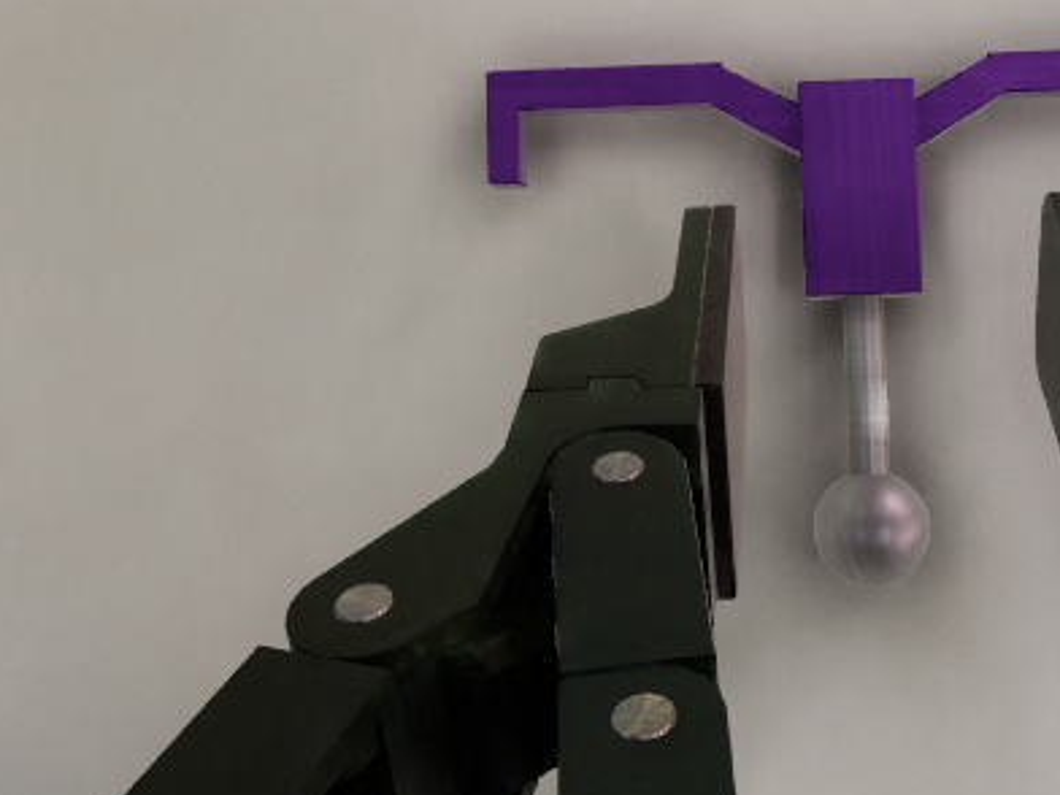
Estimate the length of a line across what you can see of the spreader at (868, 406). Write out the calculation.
Physical span ≈ 6.0 cm
Edges: (856, 78), (875, 586)
Apparent span = sqrt((875 - 856)^2 + (586 - 78)^2) = 508 px
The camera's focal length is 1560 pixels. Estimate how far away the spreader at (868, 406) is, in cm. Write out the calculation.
Distance = focal length * physical span / apparent span = 1560 * 6.0 / 508 = 18.4 cm
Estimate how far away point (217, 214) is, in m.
0.197
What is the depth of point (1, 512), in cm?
19.8
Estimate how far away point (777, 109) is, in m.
0.189
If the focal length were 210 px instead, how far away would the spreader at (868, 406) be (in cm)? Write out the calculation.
Distance = focal length * physical span / apparent span = 210 * 6.0 / 508 = 2.5 cm
